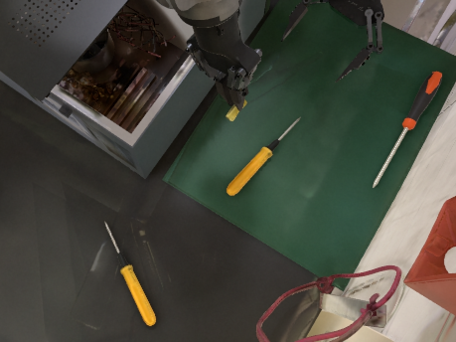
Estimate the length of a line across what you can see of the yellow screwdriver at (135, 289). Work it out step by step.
Real size ≈ 17.0 cm
Endpoints: (105, 225), (152, 325)
Size in pixels = √((152 − 105)² + (325 − 225)²) = 110 px
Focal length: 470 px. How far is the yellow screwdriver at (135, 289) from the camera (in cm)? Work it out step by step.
Distance from the camera = focal length × real size / size in pixels = 470 × 17.0 / 110 = 72.6 cm
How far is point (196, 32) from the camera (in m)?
0.50
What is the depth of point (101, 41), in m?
0.78
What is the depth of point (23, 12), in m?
0.69
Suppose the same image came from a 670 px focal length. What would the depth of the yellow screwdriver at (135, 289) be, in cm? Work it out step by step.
Distance from the camera = focal length × real size / size in pixels = 670 × 17.0 / 110 = 103.5 cm
